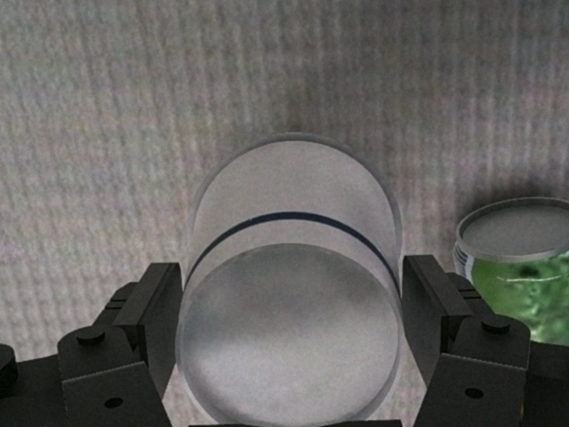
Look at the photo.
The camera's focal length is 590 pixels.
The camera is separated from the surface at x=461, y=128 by 0.256 m.
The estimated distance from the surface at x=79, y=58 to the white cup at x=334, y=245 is 0.171 m.
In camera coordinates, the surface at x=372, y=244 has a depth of 0.137 m.
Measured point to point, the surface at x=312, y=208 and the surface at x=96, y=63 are 0.150 m apart.
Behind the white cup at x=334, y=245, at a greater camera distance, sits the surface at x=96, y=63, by 0.123 m.
